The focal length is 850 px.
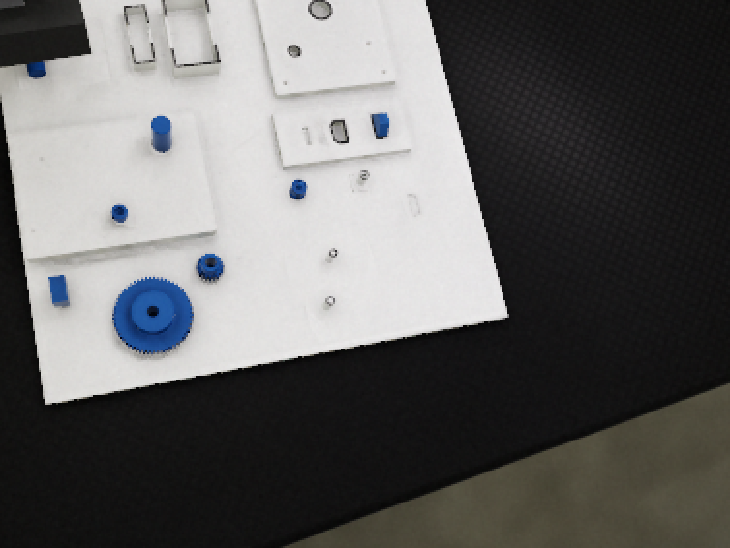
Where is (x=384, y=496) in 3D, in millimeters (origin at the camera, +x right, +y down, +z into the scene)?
(15, 178, 681)

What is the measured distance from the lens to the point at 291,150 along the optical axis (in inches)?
28.62

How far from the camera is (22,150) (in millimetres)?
673

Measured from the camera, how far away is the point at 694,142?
83.2 centimetres

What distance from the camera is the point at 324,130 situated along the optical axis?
0.74 meters

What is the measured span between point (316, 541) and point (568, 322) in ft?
2.56

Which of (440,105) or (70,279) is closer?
(70,279)

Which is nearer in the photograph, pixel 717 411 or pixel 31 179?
pixel 31 179

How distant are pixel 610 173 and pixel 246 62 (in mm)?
349

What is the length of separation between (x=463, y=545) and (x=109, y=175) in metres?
0.99

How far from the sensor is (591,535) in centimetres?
147.9

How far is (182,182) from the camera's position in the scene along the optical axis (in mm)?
694

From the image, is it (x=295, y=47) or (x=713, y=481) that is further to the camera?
(x=713, y=481)

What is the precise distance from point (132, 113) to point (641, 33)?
498 millimetres

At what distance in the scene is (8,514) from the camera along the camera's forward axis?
62.0 centimetres

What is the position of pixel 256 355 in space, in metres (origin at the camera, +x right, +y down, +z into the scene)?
(-0.087, 0.065, 0.683)

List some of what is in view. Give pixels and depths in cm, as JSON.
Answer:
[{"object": "white task board", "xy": [194, 22], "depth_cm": 74.9}, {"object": "large blue gear", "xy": [157, 328], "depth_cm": 65.2}]

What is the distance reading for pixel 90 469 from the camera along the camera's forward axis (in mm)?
640
